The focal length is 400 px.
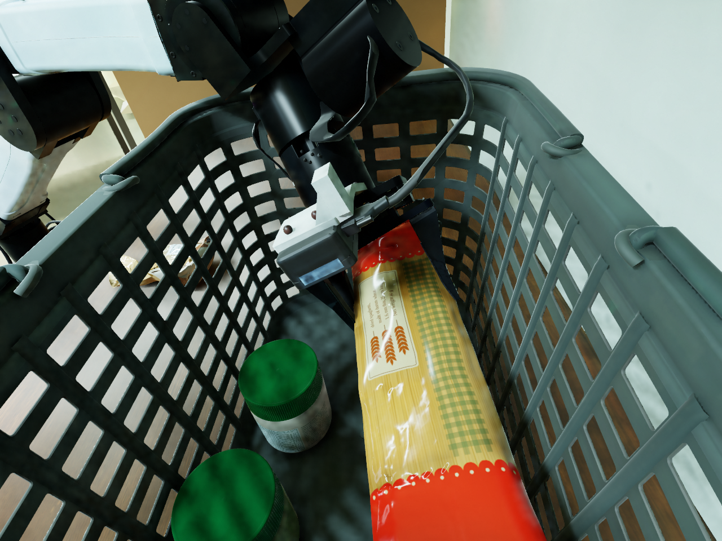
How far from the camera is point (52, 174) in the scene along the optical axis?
50.3 centimetres

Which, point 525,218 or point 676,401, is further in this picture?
point 525,218

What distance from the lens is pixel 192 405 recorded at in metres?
0.442

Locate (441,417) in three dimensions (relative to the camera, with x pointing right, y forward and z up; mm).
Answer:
(47, 230, -86)

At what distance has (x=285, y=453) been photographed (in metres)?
0.360

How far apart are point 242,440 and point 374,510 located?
0.647 feet

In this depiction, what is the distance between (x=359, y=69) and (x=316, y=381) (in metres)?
0.233

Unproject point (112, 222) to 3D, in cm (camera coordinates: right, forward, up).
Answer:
(-15.5, 24.6, 3.0)

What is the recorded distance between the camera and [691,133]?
0.284m

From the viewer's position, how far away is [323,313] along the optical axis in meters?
0.491

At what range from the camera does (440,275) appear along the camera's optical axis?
0.296 m

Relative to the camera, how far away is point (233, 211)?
39.7 centimetres

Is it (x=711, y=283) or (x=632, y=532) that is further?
(x=632, y=532)

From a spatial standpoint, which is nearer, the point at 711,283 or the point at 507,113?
the point at 711,283

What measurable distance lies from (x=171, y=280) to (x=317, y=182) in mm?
154

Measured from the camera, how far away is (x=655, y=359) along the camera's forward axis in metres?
0.145

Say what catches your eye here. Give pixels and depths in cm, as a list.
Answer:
- grey plastic basket (330, 490): 33.2 cm
- green lidded jar (298, 430): 33.1 cm

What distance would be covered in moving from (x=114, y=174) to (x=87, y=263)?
2.68 inches
